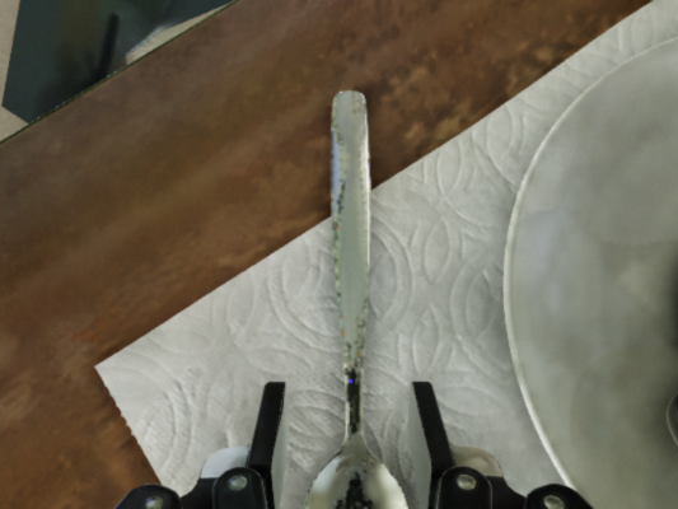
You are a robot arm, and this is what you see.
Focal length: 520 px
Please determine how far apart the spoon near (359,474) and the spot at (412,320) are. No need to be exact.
0.06 m

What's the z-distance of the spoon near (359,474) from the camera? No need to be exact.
0.19 m

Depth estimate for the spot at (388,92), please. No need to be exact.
0.23 m

